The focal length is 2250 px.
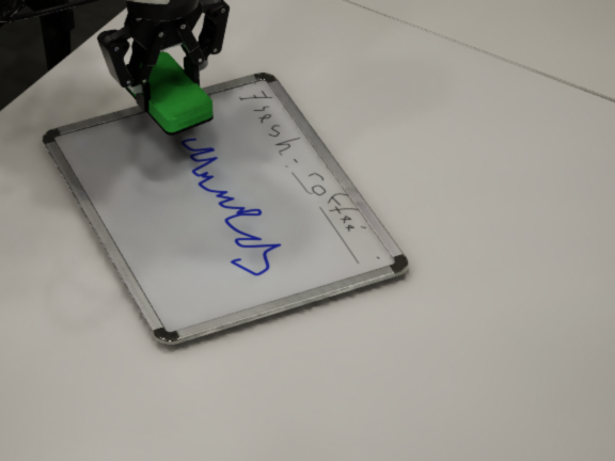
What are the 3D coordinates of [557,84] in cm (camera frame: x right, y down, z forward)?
(27.6, -16.1, 248.4)

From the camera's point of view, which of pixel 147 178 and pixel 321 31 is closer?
pixel 147 178

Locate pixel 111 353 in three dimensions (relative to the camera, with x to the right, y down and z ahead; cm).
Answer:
(-18.9, 11.9, 216.9)

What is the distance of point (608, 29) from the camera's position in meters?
2.56

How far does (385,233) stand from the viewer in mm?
2279

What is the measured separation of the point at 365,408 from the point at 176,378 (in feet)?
0.60

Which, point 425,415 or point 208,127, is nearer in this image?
point 425,415

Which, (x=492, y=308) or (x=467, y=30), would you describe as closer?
(x=492, y=308)

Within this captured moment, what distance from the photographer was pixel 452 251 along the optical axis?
7.473 feet

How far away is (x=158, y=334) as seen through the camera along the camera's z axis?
2168mm

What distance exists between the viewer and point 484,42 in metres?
2.55

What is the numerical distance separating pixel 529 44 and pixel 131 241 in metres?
0.55

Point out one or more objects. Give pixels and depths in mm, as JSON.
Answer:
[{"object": "green eraser", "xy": [184, 106], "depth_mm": 2315}, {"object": "whiteboard", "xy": [177, 203], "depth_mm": 2323}]

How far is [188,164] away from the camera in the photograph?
237.0 cm

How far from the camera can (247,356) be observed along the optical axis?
2165mm

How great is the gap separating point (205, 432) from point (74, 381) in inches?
5.67

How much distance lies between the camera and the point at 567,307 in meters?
2.21

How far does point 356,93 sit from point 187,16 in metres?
0.27
